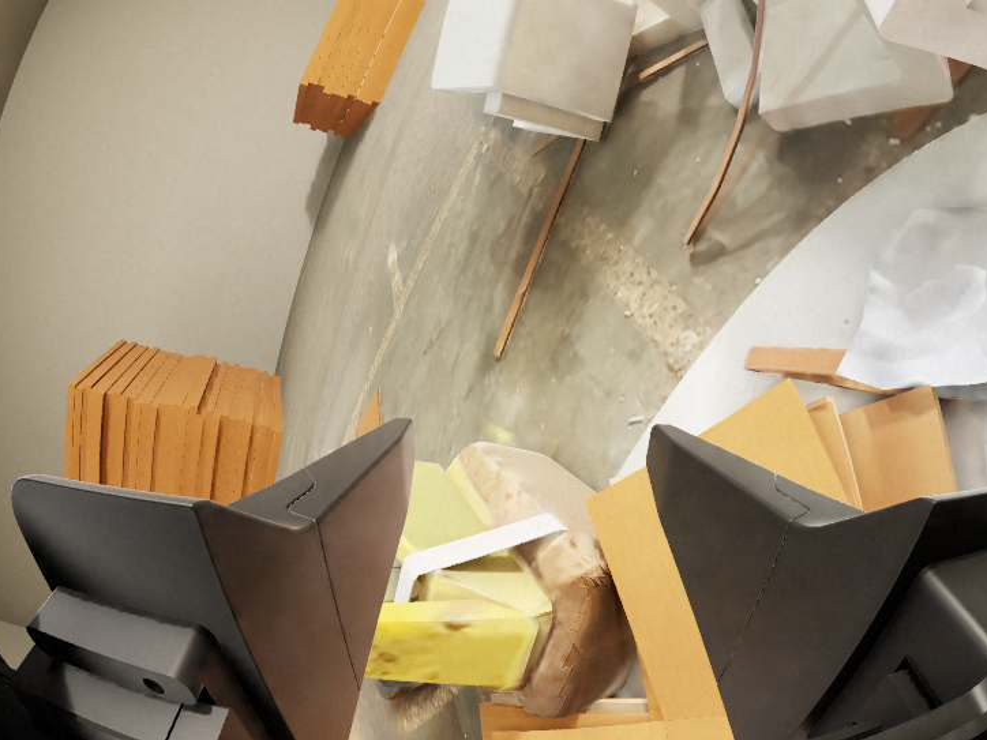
Looking at the gripper, is the thin brown strip near <740, 124> off to its left or its right? Answer in JSON. Answer: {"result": "right"}
Looking at the gripper, is the crumpled white sheet near <948, 314> off to its left or its right? Answer in JSON. Answer: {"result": "right"}
Looking at the gripper, is the spot at pixel <945, 33> off to its left or its right? Answer in JSON. Answer: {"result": "right"}
Looking at the gripper, is the spot at pixel <398, 667> off to its left or its right? Answer in JSON. Answer: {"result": "left"}
State the up/down offset of the crumpled white sheet near <948, 314> from the gripper's pointing line in the gripper's frame. (in inches) Answer in JSON. Count up as positive. Answer: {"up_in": 0.7}
